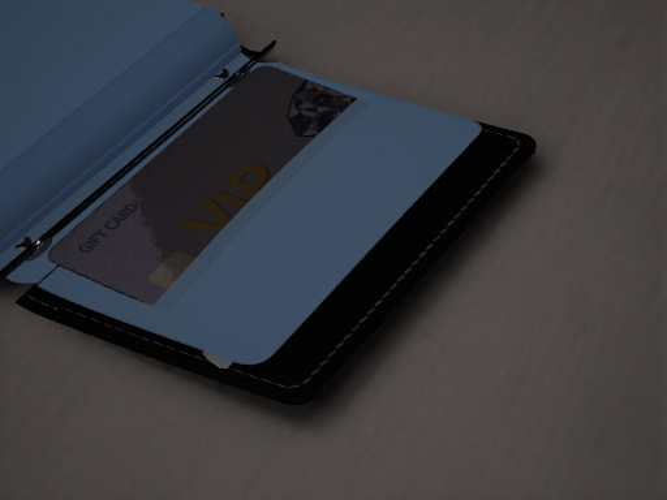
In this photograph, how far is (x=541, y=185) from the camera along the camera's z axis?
0.439 metres

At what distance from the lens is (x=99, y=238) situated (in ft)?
1.363

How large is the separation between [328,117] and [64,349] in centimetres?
9.2

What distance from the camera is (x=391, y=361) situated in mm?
395

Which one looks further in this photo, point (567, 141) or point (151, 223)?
point (567, 141)

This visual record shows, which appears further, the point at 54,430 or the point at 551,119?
the point at 551,119

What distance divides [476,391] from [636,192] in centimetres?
7.6

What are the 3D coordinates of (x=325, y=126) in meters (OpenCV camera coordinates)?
(-0.002, -0.029, 0.446)

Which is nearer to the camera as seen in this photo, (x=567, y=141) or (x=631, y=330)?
(x=631, y=330)

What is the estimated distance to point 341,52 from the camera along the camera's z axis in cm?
47.9

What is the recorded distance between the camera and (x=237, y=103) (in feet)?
1.487

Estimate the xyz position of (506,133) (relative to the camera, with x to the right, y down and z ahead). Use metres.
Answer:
(0.040, -0.027, 0.444)

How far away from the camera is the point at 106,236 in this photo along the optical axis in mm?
416

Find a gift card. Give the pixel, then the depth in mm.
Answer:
[254, 141], 442 mm

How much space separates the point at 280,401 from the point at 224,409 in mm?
14

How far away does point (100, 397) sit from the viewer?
15.23 inches

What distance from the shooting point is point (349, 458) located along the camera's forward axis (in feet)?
1.228

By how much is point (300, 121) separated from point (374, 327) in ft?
0.245
